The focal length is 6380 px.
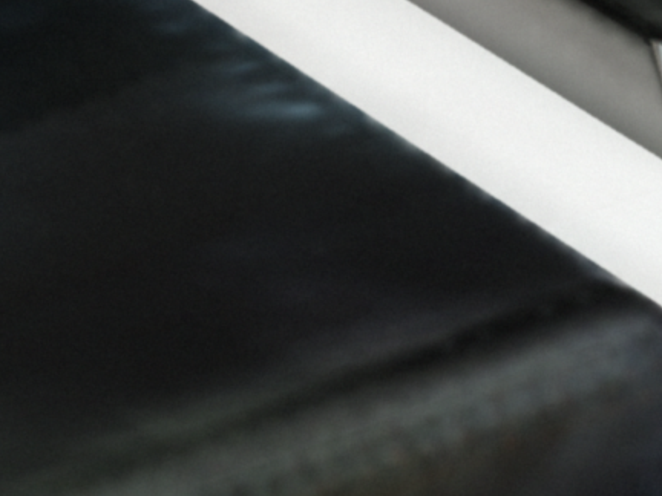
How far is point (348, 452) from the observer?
0.506 metres

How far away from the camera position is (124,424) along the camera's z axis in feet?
1.676

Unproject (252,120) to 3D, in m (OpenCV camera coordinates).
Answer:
(-0.007, -0.011, 0.564)

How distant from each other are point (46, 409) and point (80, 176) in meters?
0.047

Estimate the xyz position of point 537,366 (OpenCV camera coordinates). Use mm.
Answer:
(17, 10, 512)

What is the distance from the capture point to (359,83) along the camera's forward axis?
602 millimetres

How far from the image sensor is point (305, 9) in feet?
2.041

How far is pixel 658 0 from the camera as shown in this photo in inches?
22.70

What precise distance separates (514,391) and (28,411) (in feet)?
0.130

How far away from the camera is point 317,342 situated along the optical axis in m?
0.519

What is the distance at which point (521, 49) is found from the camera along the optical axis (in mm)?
597

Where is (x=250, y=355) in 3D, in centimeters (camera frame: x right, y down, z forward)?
(-0.7, 0.9, 51.9)

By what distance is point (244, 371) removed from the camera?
1.694 feet

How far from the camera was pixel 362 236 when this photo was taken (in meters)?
0.537
